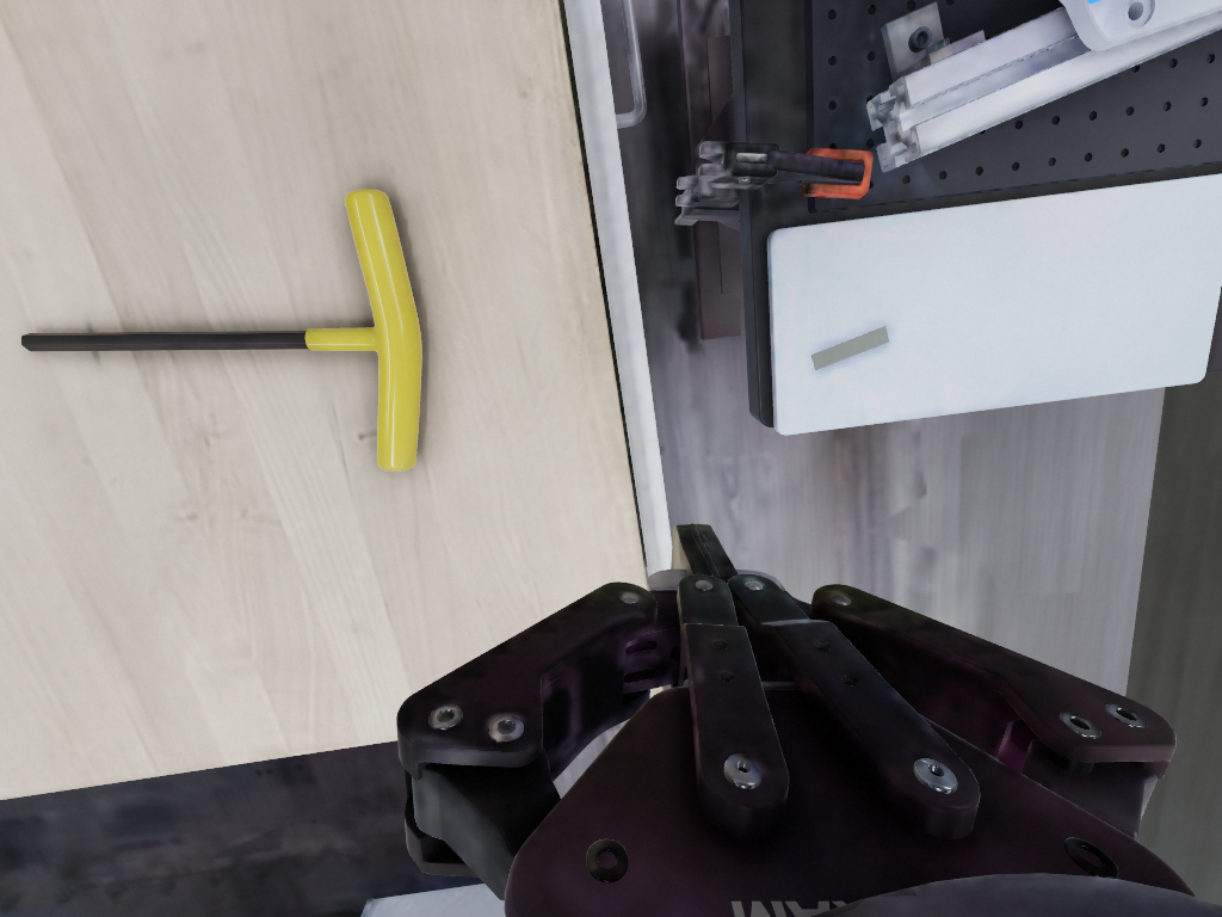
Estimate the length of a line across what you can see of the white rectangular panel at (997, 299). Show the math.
True size ≈ 15.3 cm
Endpoints: (985, 203), (1011, 406)
Apparent size = √((1011 - 985)² + (406 - 203)²) = 205 px
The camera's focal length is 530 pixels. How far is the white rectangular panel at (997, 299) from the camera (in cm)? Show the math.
Depth = focal length · true size / apparent size = 530 · 15.3 / 205 = 39.6 cm
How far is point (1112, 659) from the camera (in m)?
1.355
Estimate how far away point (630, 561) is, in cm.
30.3
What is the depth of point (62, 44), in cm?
23.0
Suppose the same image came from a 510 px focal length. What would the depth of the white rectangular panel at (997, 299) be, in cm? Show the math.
Depth = focal length · true size / apparent size = 510 · 15.3 / 205 = 38.1 cm
